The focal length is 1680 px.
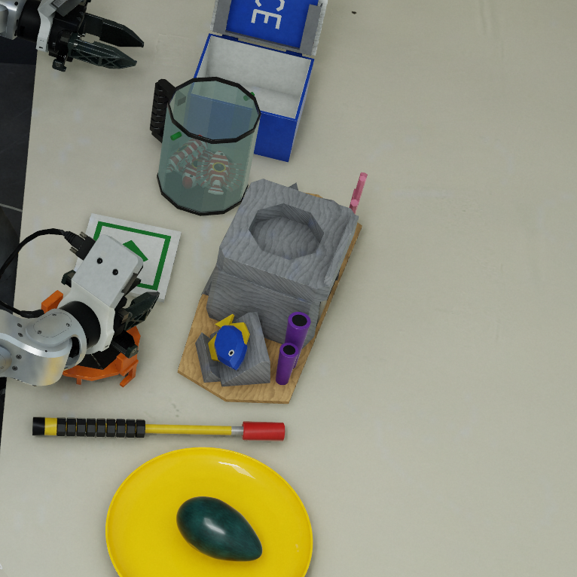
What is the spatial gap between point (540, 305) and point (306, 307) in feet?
1.020

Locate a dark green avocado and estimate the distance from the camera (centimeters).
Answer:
[216, 532], 159.4 centimeters

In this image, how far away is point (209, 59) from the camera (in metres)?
2.066

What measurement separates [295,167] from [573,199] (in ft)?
1.124

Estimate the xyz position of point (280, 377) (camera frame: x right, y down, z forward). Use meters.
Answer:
(-0.008, 0.093, 1.772)

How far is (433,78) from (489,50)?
10.4cm

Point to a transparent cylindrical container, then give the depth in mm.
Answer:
(212,107), 1946 mm

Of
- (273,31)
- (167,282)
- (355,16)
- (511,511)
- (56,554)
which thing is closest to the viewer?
(56,554)

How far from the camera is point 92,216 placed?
1.898 m

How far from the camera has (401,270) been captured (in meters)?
1.925

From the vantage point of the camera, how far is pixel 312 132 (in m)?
2.054

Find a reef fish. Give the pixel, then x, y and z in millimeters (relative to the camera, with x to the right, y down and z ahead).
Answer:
[224,342], at (-68, 57, 1767)

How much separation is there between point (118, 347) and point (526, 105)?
2.403ft

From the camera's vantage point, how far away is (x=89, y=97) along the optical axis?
6.674 ft

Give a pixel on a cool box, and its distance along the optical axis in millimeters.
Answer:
(282, 100), 2075 millimeters

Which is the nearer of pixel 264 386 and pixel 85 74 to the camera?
pixel 264 386

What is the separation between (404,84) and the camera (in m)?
2.138

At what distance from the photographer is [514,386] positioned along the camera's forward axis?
1839mm

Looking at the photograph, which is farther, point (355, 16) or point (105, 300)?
point (355, 16)

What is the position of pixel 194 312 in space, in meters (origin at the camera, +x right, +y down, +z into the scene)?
(-0.103, 0.027, 1.837)

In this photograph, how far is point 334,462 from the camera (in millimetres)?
1735
